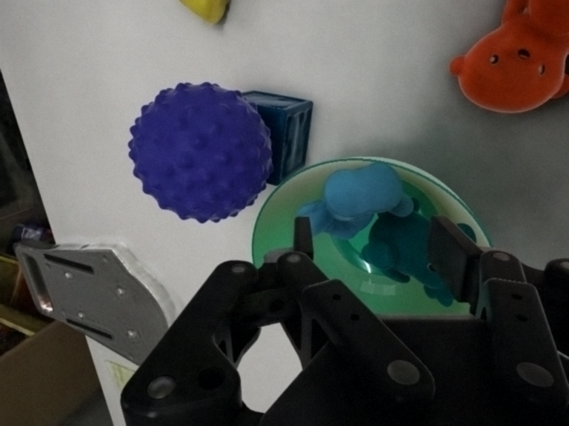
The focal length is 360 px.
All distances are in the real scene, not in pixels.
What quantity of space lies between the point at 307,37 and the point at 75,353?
3.374 feet

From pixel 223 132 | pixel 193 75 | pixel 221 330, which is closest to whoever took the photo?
pixel 221 330

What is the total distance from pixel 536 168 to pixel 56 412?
1.162 meters

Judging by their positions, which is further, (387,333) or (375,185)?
(375,185)

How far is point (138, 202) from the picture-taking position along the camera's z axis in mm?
402

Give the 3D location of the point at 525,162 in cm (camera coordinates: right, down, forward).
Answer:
(15.8, -3.3, 23.2)

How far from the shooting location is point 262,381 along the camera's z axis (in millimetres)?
431

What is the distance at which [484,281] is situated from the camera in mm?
106

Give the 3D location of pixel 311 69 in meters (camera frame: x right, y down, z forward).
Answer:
(0.020, -0.108, 0.267)

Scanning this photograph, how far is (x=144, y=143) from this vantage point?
0.617ft

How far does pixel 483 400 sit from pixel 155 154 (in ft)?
0.558

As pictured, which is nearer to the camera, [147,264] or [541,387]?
[541,387]

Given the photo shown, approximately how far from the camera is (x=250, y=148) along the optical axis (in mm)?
194

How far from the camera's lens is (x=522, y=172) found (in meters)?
0.235

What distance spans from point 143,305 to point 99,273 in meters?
0.073

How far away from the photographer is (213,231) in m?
0.371

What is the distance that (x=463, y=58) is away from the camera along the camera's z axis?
20.9 centimetres
